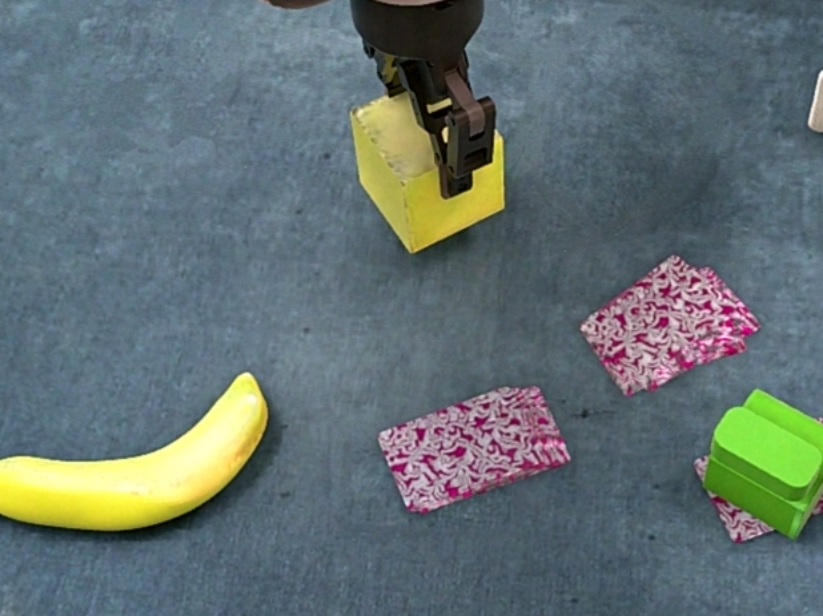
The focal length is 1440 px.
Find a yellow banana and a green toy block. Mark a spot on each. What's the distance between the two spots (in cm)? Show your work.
Yellow banana: pixel (172, 486), depth ≈ 81.7 cm
Green toy block: pixel (758, 445), depth ≈ 80.3 cm
Difference in the image plane ≈ 33.0 cm
Depth difference = 81.7 − 80.3 = 1.4 cm
Distance = √(difference in the image plane² + depth difference²) = √(33.0² + 1.4²) = 33.0 cm
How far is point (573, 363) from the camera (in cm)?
90.3
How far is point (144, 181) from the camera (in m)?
0.995
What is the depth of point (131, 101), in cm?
104.1
